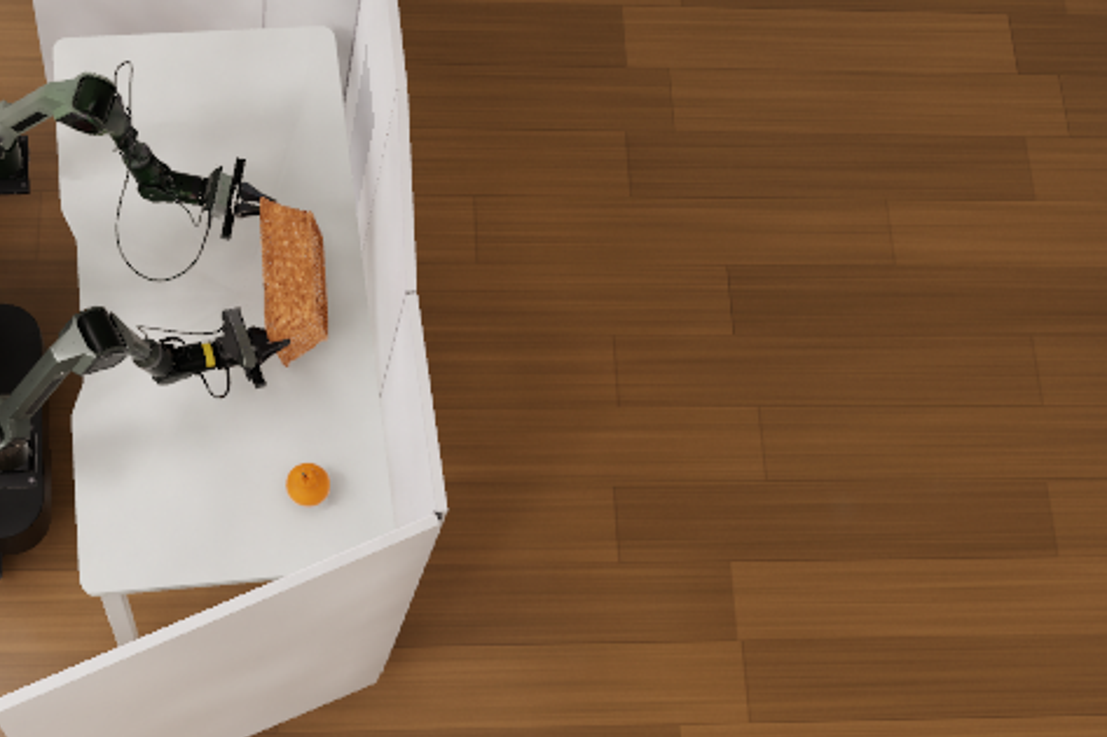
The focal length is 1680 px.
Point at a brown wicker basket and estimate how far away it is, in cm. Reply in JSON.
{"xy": [289, 258], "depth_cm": 318.7}
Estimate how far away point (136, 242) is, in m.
3.359
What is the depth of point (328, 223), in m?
3.414
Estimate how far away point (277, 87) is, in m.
3.512
